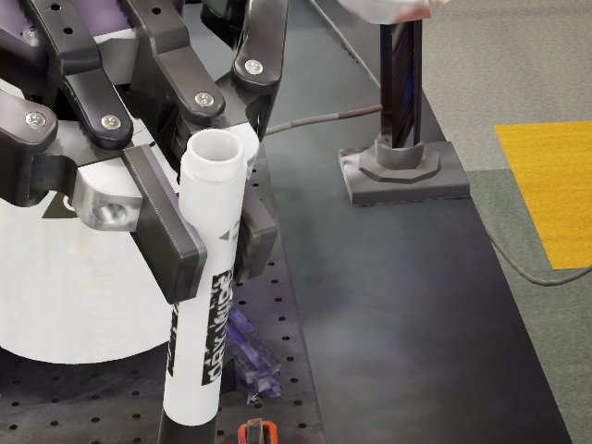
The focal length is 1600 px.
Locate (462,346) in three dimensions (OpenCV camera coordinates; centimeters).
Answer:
(11.3, 8.4, 108.7)

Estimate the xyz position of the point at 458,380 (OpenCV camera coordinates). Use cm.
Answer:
(10.7, 10.4, 105.2)

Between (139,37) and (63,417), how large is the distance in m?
0.604

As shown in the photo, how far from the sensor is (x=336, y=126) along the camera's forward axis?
1.397 m

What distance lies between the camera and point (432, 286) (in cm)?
115.7

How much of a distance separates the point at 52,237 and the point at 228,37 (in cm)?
52.3

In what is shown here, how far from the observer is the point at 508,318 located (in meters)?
1.116

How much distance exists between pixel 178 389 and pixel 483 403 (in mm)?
607

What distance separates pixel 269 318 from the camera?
3.615ft

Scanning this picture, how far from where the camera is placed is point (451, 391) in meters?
1.041

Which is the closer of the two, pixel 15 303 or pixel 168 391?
pixel 168 391

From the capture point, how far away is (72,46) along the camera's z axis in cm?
42.3

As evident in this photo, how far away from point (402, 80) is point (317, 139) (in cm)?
15.2

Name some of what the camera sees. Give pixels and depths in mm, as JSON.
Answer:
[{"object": "marker", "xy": [203, 206], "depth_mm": 398}, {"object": "thin cable", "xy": [359, 114], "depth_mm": 1236}]

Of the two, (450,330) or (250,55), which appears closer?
(250,55)

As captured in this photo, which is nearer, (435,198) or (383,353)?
(383,353)

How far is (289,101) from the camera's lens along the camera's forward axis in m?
1.447

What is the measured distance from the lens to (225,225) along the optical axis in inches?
15.89
